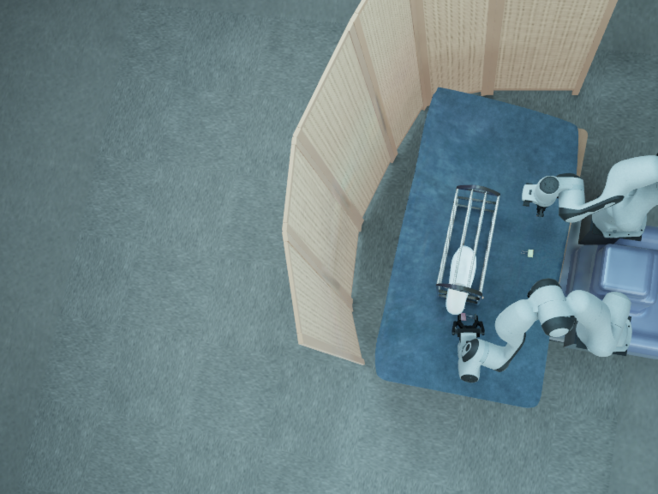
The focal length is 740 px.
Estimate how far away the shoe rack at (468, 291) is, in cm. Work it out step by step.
Real size ≈ 42.7 cm
Opposite edges: (459, 291), (479, 186)
Size in the image = √((479 - 459)² + (291 - 186)²) = 107 px
Distance from the camera = focal length × real size / size in the image = 740 × 42.7 / 107 = 295.3 cm
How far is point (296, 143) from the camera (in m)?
2.575
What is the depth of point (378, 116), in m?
3.499
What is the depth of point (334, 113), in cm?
286.9
